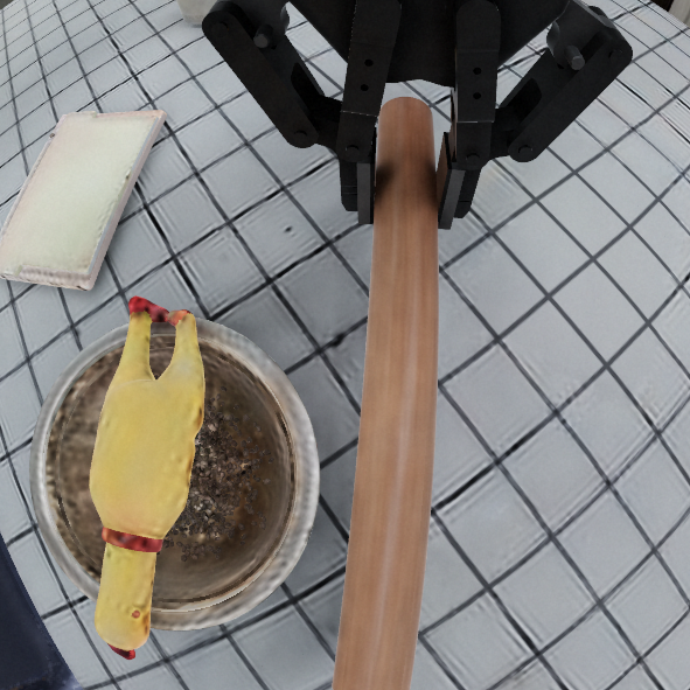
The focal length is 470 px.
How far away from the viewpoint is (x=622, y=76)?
27.7 centimetres

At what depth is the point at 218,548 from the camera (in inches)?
7.48

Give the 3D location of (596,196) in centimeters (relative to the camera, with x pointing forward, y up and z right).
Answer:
(24.6, 8.6, 15.5)

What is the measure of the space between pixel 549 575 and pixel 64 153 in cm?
39.5

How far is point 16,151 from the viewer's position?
0.297m

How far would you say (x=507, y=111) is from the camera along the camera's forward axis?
14.6 centimetres

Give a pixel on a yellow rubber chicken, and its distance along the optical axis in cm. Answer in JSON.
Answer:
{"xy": [160, 441], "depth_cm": 14.7}

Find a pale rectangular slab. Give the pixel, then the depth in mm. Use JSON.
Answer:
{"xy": [35, 238], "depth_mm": 251}

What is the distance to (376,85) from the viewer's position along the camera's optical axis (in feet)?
0.399

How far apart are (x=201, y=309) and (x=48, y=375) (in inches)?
4.10

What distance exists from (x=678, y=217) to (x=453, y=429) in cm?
20.2

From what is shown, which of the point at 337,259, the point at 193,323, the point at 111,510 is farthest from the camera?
the point at 337,259

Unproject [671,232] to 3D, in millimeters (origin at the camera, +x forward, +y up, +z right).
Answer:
(236, 63, 205)

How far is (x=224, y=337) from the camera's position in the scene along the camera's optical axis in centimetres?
19.0

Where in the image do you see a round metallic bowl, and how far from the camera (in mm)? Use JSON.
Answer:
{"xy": [270, 545], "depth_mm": 174}

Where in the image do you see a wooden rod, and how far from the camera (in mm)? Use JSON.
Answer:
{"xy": [385, 472], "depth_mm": 141}

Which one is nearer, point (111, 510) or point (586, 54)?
point (586, 54)

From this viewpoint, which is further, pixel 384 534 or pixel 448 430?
pixel 448 430

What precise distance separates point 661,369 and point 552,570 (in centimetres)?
11.9

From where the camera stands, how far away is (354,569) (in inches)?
5.35

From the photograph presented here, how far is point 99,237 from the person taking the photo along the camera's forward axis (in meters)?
0.247
